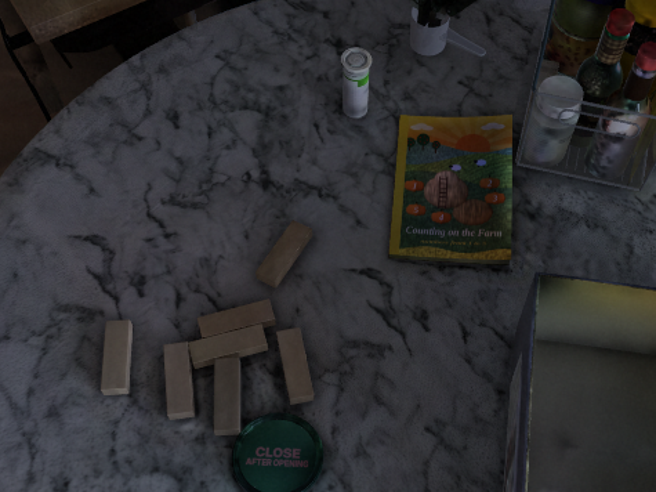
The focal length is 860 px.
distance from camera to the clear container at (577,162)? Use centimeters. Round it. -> Maybe 95 cm.
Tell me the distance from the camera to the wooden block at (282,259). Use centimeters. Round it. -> That's 91 cm.
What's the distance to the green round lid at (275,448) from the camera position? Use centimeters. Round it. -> Roughly 81 cm.
